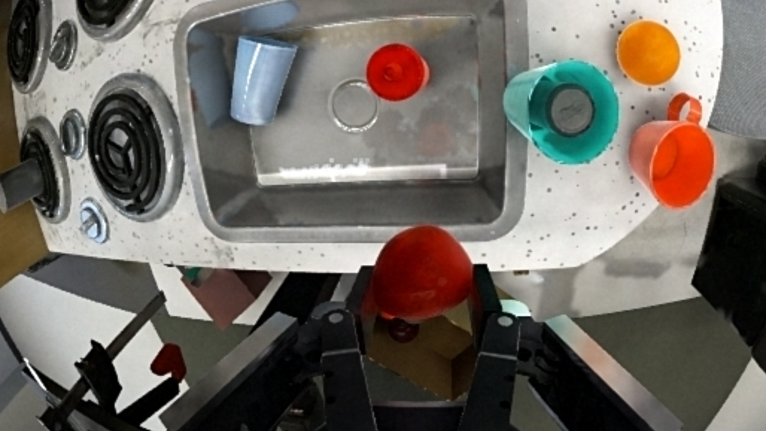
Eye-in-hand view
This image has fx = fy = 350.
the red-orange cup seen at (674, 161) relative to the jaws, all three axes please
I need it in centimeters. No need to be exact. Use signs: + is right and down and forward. [+18, -5, +7]
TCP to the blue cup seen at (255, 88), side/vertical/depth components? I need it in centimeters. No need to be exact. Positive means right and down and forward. [-13, -9, +11]
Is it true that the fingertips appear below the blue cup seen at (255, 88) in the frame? yes
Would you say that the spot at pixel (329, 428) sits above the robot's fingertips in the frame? no
